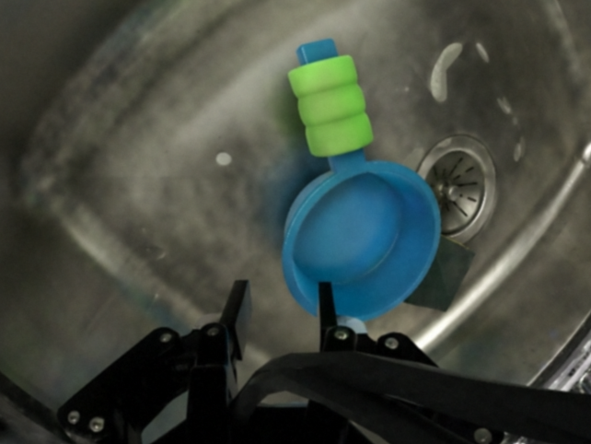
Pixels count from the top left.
**Question:** Estimate how far the blue container near (347, 230) lies from point (69, 252) in the physical scene.
**Answer:** I'd say 21.5 cm.

**Question:** what is distance of point (586, 369) to the camera
**Answer:** 15.2 cm from the camera.

**Question:** hey which is further back, the blue container near (347, 230) or point (62, 252)
**Answer:** The blue container near (347, 230) is more distant.

